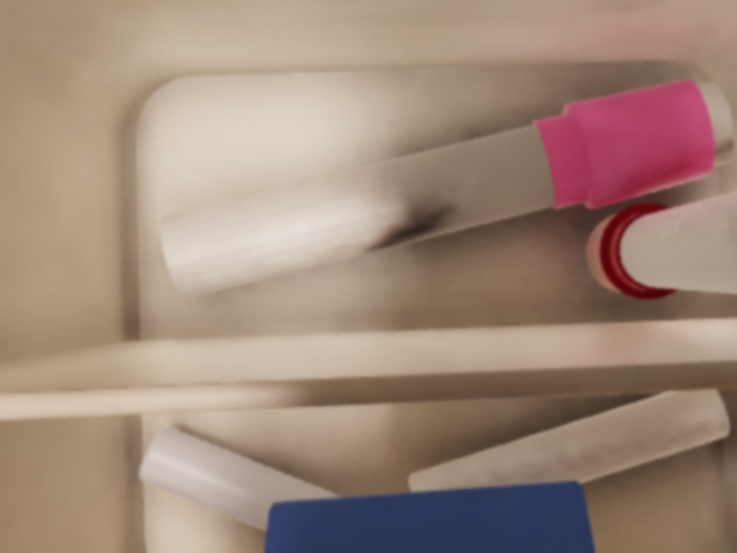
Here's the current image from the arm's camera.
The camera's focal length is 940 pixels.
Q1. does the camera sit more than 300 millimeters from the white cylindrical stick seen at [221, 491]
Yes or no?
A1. no

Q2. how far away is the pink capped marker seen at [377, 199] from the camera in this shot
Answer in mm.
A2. It's roughly 157 millimeters from the lens.

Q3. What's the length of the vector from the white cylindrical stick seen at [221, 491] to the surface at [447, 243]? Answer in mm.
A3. About 59 millimeters.

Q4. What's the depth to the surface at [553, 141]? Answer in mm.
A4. The camera is 154 millimeters from the surface at [553, 141].

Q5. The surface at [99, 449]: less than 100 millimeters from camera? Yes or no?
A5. no

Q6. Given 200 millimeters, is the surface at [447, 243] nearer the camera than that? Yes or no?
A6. yes

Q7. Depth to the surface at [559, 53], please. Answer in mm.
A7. It's roughly 162 millimeters from the lens.

